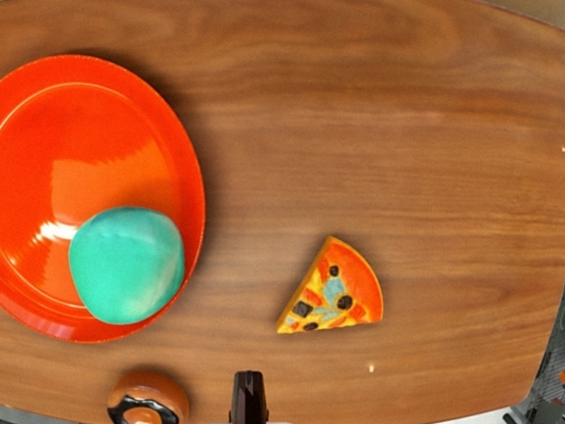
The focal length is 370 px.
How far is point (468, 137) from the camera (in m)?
0.214
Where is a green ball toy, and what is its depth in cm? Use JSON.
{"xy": [136, 246], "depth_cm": 17.2}
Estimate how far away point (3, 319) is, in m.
0.246
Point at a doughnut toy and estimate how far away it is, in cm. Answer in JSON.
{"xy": [148, 415], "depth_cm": 23.3}
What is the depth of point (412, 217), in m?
0.225
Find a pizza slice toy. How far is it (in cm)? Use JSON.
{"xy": [341, 299], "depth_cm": 21.8}
